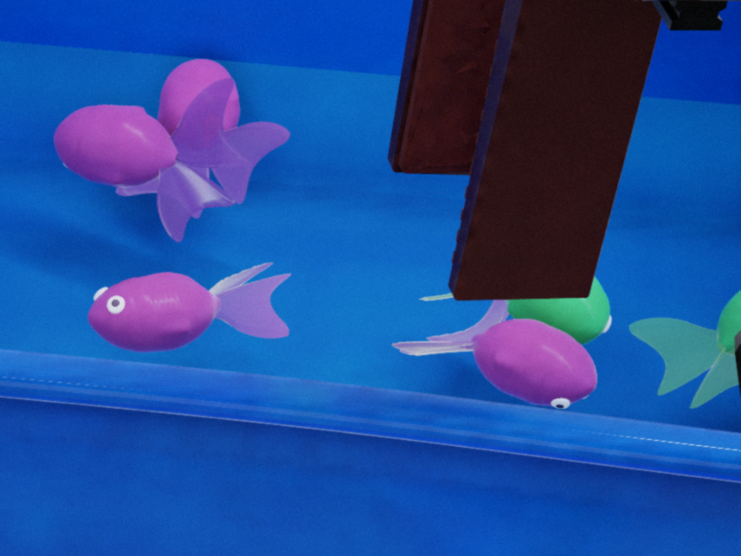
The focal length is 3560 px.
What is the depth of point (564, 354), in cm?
66.6
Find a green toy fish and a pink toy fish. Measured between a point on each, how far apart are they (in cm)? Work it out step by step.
Green toy fish: at (683, 357), depth ≈ 68.2 cm
Pink toy fish: at (169, 318), depth ≈ 68.0 cm
Gap in the image plane ≈ 9.9 cm
Depth gap = 68.2 - 68.0 = 0.2 cm
Straight-line distance = √(gap in the image plane² + depth gap²) = √(9.9² + 0.2²) = 9.9 cm
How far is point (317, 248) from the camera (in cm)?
74.9
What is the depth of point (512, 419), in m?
0.57
